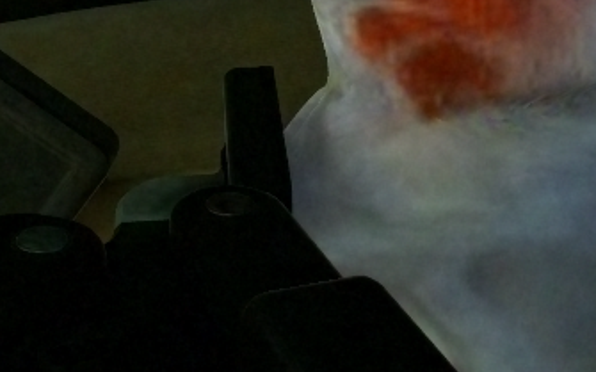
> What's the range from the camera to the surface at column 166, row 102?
That's 36.7 cm.
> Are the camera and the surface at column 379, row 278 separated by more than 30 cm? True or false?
False
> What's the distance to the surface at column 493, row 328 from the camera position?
Roughly 14.5 cm from the viewpoint.
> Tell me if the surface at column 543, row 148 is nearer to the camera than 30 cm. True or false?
True
